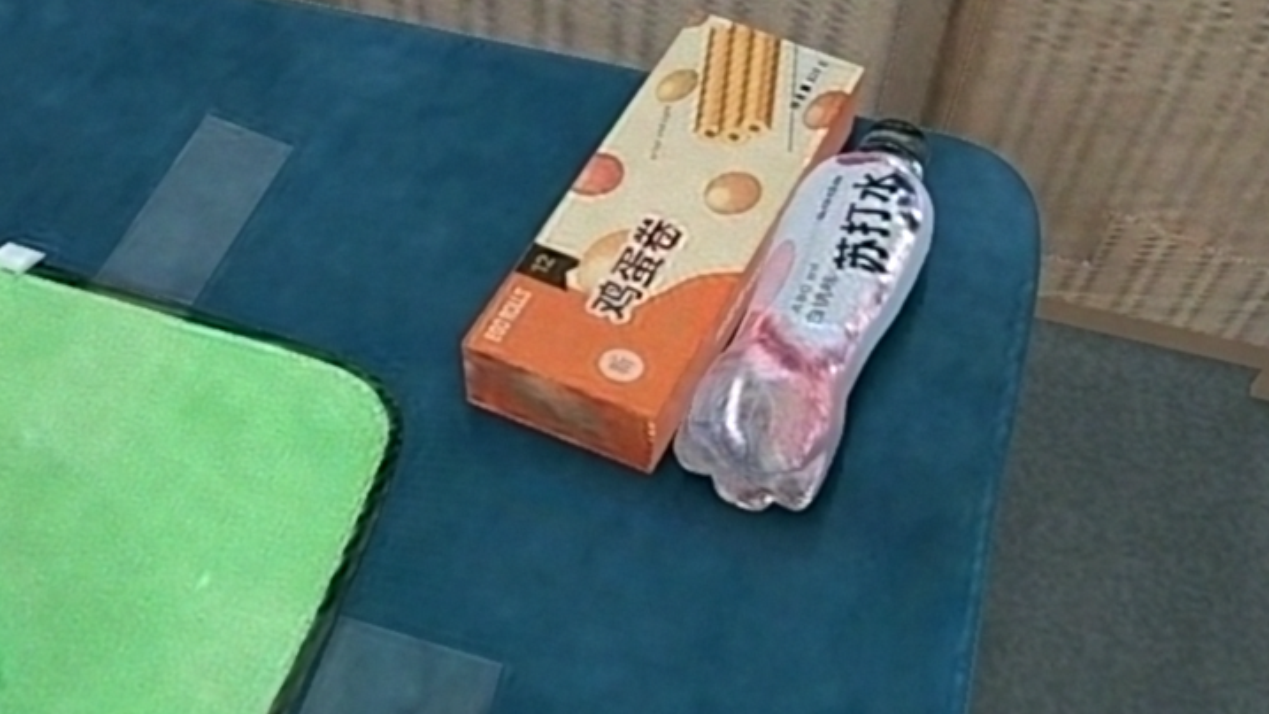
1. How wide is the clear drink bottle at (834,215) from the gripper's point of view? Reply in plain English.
Just about 0.053 m.
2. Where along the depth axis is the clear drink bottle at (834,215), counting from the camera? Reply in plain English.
Looks like 0.584 m.
